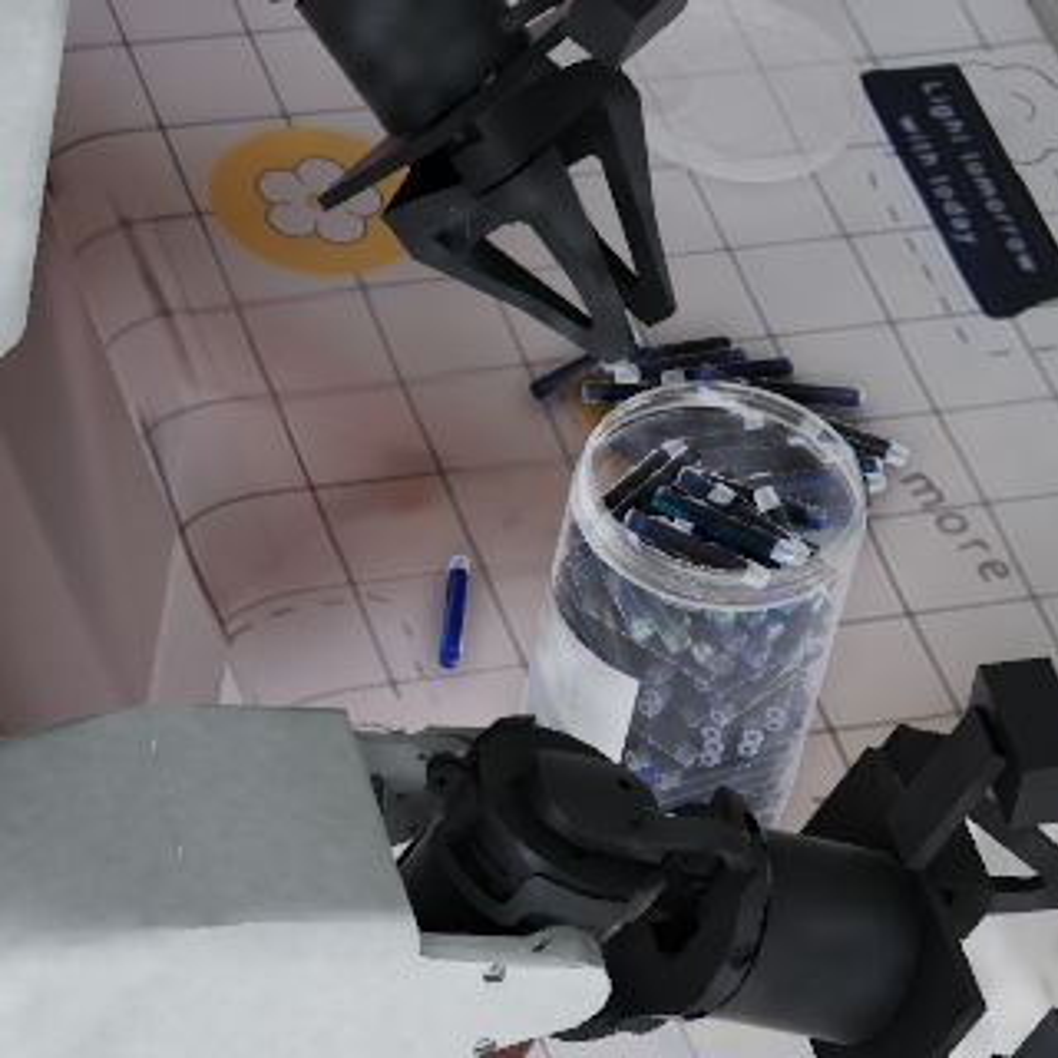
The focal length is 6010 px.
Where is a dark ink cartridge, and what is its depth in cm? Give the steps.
Position in the image: (672, 507)
Edge pixels: (655, 495), (796, 557)
Size in pixels = sqrt((796 - 655)^2 + (557 - 495)^2) = 154 px
Physical size ≈ 5.1 cm
Depth = focal length * physical size / size in pixels = 6010 * 5.1 / 154 = 199.0 cm
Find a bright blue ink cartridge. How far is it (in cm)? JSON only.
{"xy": [451, 610], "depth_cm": 210.7}
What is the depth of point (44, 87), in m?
1.639
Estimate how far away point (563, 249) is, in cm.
193.0
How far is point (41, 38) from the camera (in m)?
1.624
